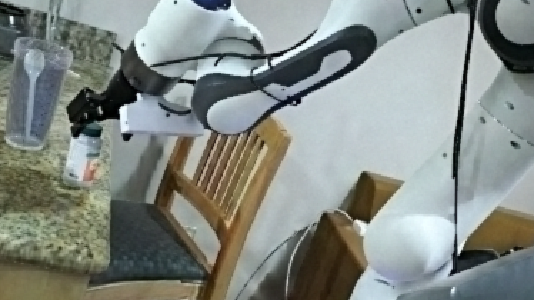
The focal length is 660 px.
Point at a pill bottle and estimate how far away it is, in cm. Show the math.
Pixel: (73, 170)
Edge pixels: (75, 185), (88, 136)
Size in pixels = √((88 − 75)² + (185 − 136)²) = 51 px
Physical size ≈ 8.9 cm
Depth = focal length × physical size ÷ size in pixels = 660 × 8.9 ÷ 51 = 115.2 cm
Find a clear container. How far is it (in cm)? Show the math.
Pixel: (29, 132)
Edge pixels: (11, 147), (47, 41)
Size in pixels = √((47 − 11)² + (147 − 41)²) = 112 px
Physical size ≈ 20.3 cm
Depth = focal length × physical size ÷ size in pixels = 660 × 20.3 ÷ 112 = 119.6 cm
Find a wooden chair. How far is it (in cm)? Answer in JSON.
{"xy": [167, 267], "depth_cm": 170.7}
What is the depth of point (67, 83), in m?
1.686
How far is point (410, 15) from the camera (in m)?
0.827
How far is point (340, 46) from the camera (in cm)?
82.0
